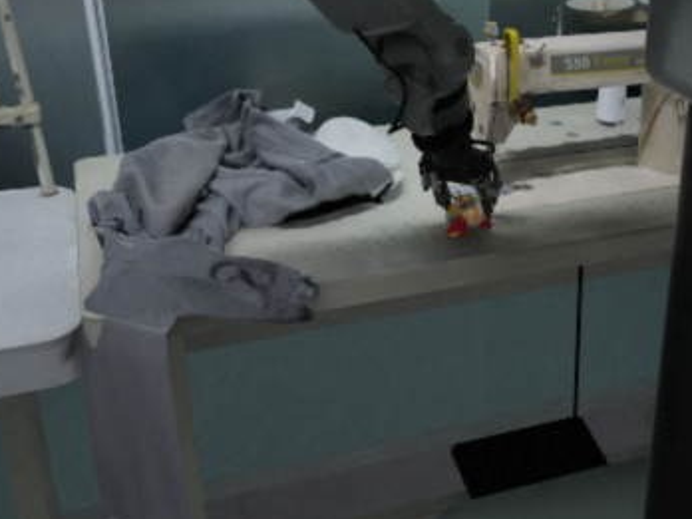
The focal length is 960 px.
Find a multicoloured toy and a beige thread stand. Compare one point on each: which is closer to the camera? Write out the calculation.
Multicoloured toy: pixel (466, 215), depth ≈ 124.1 cm
Beige thread stand: pixel (603, 12), depth ≈ 170.2 cm
Depths: 124.1 < 170.2
Closer to the camera: multicoloured toy
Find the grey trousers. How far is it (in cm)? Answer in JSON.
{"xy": [223, 152], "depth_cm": 137.2}
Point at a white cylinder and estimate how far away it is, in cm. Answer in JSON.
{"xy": [607, 96], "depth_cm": 167.0}
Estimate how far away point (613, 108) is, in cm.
167.4
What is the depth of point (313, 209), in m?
1.271
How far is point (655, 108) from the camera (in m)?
1.458
